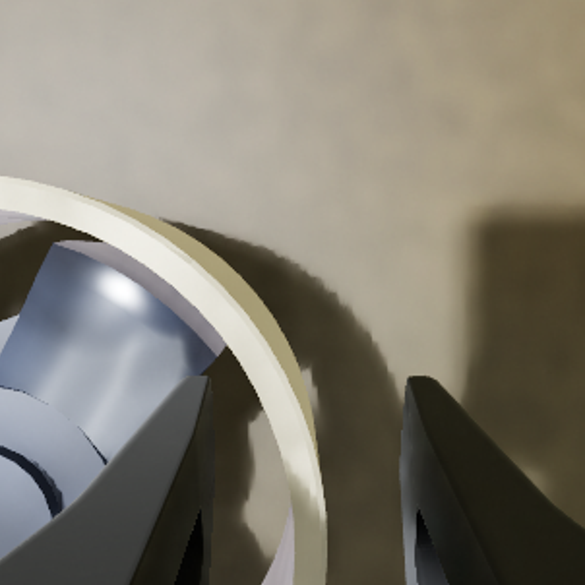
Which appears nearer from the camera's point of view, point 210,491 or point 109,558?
point 109,558

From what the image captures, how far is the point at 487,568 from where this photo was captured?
0.238 feet

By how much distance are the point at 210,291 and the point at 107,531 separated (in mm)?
43

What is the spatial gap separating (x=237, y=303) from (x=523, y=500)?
0.149 feet

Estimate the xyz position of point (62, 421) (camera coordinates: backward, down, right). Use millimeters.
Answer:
(-126, 16, -28)

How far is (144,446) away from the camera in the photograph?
0.091m

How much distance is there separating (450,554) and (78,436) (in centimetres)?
5.6

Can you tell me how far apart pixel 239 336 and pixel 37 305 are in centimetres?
2.7

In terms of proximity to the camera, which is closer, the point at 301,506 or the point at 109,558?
the point at 109,558

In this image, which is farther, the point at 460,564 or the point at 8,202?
the point at 8,202

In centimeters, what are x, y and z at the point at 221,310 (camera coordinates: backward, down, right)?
(-11.5, 0.2, -0.8)

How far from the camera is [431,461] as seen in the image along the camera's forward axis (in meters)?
0.093

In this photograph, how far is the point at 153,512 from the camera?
7.9 cm

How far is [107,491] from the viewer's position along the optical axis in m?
0.082

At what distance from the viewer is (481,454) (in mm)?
90

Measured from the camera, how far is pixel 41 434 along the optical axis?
0.412ft

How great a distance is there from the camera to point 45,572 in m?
0.070

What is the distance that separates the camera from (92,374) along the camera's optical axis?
0.407ft

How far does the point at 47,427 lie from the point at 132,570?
0.059 m

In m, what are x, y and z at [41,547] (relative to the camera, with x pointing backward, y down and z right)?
(-0.073, 0.018, -0.018)

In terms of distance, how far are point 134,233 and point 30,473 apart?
1.26 inches
